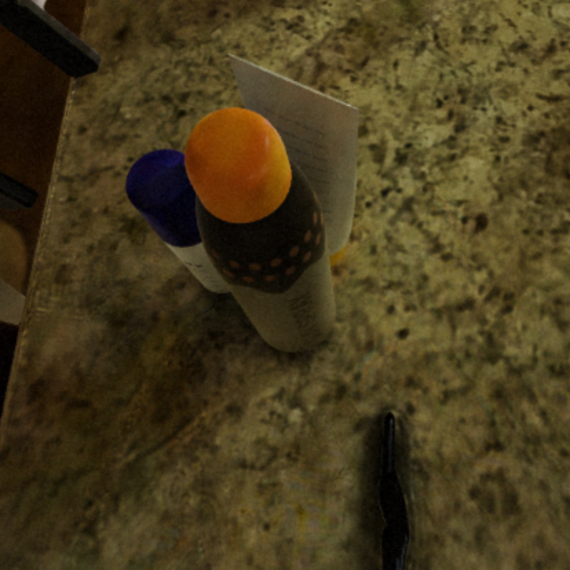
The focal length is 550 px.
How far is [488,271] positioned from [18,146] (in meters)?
1.430

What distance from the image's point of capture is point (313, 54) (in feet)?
1.360

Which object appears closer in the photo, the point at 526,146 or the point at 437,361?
the point at 437,361

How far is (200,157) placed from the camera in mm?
173

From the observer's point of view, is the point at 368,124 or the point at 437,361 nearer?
the point at 437,361

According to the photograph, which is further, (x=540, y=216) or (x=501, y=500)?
(x=540, y=216)

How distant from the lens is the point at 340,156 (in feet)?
0.784

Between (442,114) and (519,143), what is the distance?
5.7 centimetres

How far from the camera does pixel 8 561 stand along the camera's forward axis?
332 millimetres

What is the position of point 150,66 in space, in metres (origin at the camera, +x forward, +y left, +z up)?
(0.430, 0.100, 0.166)

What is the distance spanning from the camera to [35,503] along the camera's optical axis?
13.39 inches

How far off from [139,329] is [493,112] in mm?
285

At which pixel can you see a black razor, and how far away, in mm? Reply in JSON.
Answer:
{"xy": [393, 533], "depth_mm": 295}

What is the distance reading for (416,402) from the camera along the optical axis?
32.6 cm

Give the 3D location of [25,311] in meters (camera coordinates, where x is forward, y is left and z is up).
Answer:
(0.380, 0.170, -0.018)

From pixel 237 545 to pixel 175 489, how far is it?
4.9 centimetres

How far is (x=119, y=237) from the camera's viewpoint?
388 mm

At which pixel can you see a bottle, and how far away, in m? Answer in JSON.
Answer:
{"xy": [258, 196], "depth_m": 0.177}

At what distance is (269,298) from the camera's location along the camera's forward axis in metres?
0.239
